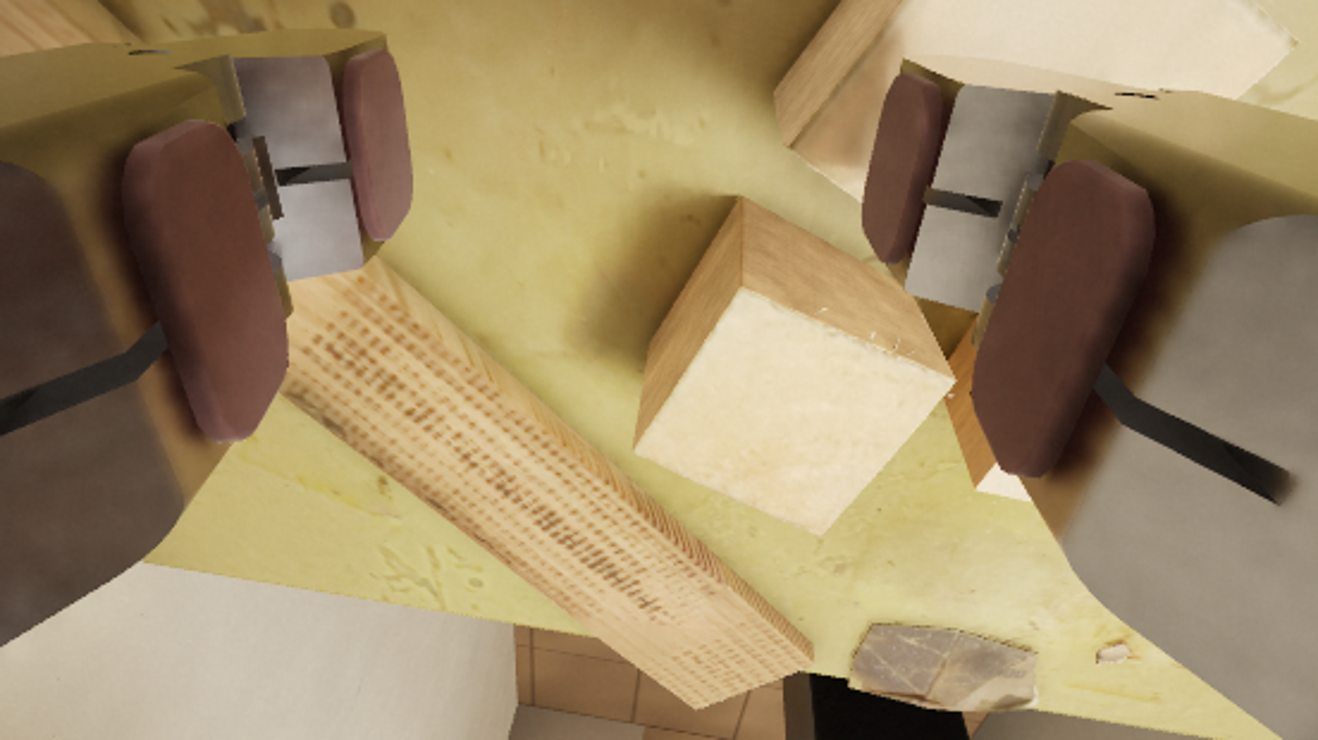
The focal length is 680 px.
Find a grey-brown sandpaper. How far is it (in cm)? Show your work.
Pixel: (977, 674)
Edges: (852, 658), (1033, 678)
Span in pixels = √((1033 - 852)² + (678 - 658)²) = 182 px
Real span ≈ 10.3 cm
Depth = focal length · real span / span in pixels = 680 · 10.3 / 182 = 38.5 cm
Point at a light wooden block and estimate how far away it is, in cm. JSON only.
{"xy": [805, 411], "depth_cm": 22.0}
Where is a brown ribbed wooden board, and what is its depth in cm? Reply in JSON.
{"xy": [562, 543], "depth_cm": 36.5}
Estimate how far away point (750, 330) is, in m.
0.204
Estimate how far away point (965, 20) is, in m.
0.151
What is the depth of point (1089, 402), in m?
0.061
